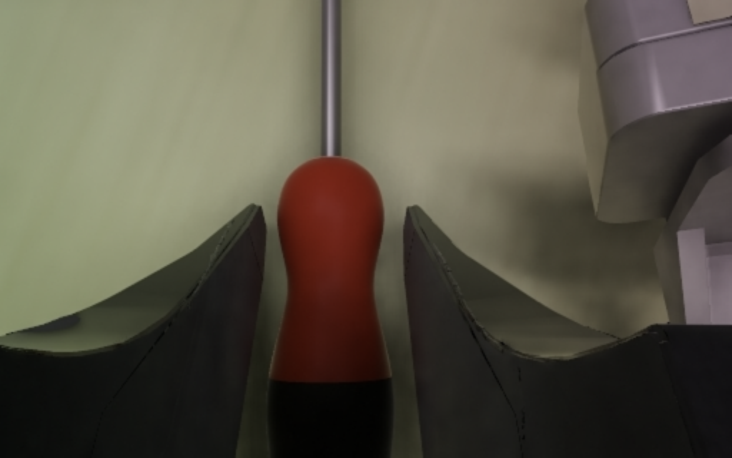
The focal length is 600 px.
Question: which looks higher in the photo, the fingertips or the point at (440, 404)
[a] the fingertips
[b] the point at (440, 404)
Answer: [a] the fingertips

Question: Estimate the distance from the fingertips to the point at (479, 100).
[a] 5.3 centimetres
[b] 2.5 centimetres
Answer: [a] 5.3 centimetres

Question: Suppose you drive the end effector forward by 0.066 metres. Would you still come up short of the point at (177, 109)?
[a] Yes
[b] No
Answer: [b] No

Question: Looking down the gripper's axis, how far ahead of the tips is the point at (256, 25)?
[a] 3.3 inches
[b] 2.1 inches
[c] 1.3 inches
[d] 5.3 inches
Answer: [b] 2.1 inches

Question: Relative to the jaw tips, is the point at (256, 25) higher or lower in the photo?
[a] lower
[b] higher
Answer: [b] higher

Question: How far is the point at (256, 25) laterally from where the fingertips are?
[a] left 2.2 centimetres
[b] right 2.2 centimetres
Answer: [a] left 2.2 centimetres

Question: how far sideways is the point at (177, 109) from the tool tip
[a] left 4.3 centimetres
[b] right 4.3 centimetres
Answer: [a] left 4.3 centimetres

